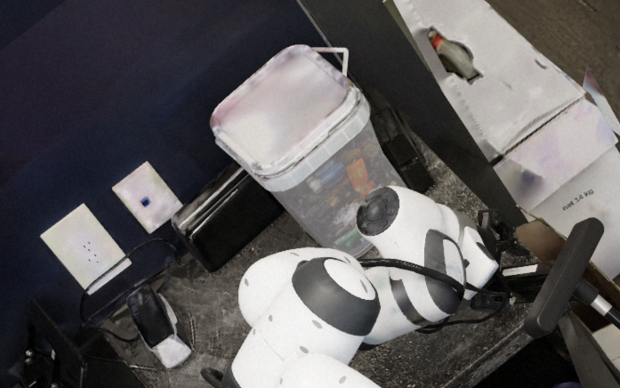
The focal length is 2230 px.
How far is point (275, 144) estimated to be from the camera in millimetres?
3237

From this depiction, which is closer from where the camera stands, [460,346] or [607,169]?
[460,346]

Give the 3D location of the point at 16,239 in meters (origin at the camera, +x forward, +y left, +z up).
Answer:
(3.435, 0.453, -0.071)

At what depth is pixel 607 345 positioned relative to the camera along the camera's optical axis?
3.375m

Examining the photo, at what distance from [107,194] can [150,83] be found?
0.195m

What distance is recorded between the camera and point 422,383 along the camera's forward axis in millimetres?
3112

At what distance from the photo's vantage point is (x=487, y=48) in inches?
168.18

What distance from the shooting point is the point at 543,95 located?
409.6 cm

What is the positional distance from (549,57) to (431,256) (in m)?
2.114

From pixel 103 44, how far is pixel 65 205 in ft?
0.894

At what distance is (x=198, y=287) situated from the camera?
350.0 centimetres

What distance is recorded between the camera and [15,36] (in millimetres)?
3272

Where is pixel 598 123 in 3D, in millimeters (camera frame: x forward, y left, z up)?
(4097, -530, 130)

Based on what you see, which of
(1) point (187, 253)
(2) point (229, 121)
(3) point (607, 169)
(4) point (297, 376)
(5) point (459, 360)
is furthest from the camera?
(3) point (607, 169)

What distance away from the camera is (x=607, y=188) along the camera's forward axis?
4194mm

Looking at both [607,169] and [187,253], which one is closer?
[187,253]

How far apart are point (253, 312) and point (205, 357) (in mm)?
856

